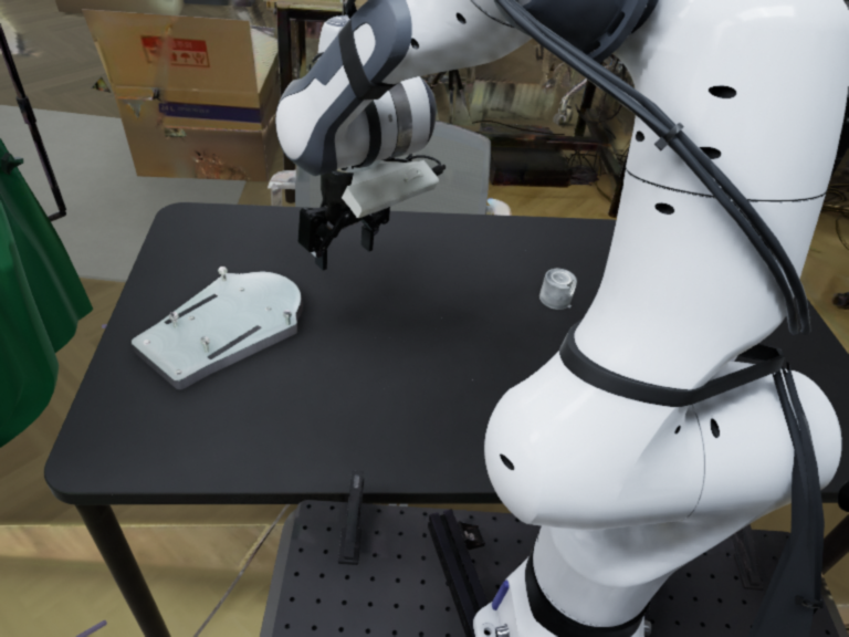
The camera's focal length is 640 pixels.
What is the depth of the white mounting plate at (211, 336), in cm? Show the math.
Physical span ≈ 28.2 cm
Opposite edges: (140, 358), (294, 282)
Apparent span = sqrt((294 - 140)^2 + (358 - 282)^2) = 172 px
Distance = focal length * physical span / apparent span = 640 * 28.2 / 172 = 104.9 cm
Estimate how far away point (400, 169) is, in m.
0.839
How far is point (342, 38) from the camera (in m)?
0.577
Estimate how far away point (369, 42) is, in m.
0.549
